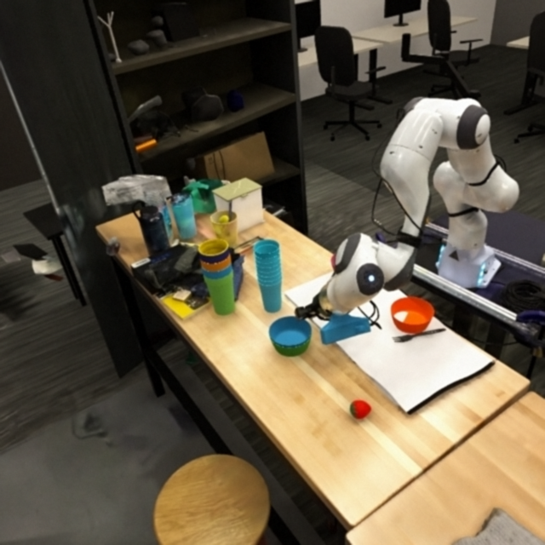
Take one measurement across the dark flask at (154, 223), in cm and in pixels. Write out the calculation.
Real size ≈ 8.5 cm
Opposite edges: (141, 229), (164, 220)
Size in pixels = √((164 − 141)² + (229 − 220)²) = 25 px
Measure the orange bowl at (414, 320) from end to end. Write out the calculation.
Real size ≈ 11.6 cm
Opposite edges: (391, 315), (433, 315)
Size in pixels = 433 − 391 = 42 px
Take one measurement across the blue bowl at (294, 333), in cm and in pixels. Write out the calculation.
Real size ≈ 12.0 cm
Opposite edges: (268, 331), (311, 331)
Size in pixels = 311 − 268 = 43 px
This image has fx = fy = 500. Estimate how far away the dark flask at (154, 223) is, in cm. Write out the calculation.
Distance = focal length × real size / size in pixels = 500 × 8.5 / 25 = 170.0 cm
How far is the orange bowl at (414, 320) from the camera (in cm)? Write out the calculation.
Distance = focal length × real size / size in pixels = 500 × 11.6 / 42 = 138.1 cm
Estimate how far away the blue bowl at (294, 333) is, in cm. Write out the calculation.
Distance = focal length × real size / size in pixels = 500 × 12.0 / 43 = 139.5 cm
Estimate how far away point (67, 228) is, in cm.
217.9
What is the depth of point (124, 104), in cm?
261.6
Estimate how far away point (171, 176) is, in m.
2.95
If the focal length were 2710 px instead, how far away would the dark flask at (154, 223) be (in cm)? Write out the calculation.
Distance = focal length × real size / size in pixels = 2710 × 8.5 / 25 = 921.4 cm
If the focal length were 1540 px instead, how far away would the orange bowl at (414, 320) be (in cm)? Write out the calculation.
Distance = focal length × real size / size in pixels = 1540 × 11.6 / 42 = 425.3 cm
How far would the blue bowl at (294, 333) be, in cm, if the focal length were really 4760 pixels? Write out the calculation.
Distance = focal length × real size / size in pixels = 4760 × 12.0 / 43 = 1328.4 cm
